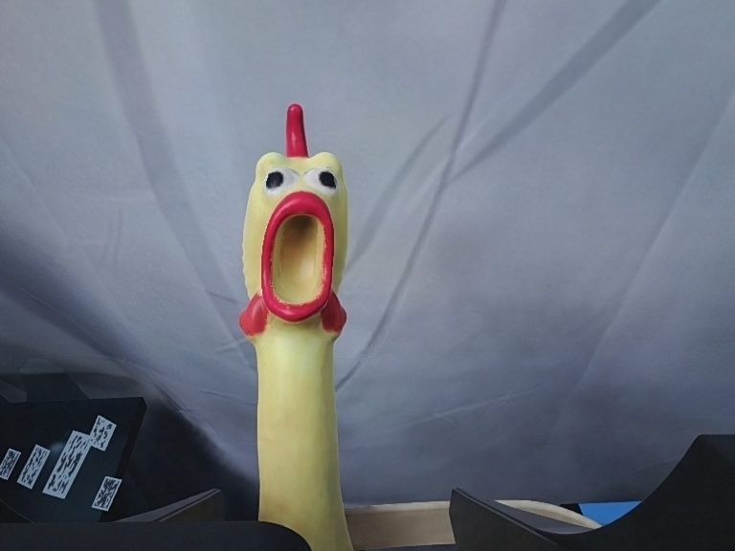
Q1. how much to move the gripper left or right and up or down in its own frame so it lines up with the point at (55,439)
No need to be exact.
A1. Left: 29 centimetres, then down: 21 centimetres.

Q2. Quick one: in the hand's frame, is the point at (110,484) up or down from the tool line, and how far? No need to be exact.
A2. Down: 23 centimetres.

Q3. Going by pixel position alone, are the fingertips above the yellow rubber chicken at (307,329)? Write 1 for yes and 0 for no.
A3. 0.

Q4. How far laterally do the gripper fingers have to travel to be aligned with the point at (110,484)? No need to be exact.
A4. Left: 22 centimetres.

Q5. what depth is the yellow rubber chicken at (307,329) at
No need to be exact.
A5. About 13 centimetres.

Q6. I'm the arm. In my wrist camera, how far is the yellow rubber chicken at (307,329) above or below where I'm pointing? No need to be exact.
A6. Up: 6 centimetres.

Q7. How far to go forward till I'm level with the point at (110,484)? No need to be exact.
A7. About 21 centimetres.

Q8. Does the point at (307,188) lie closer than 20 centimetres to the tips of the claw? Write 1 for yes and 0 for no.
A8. 1

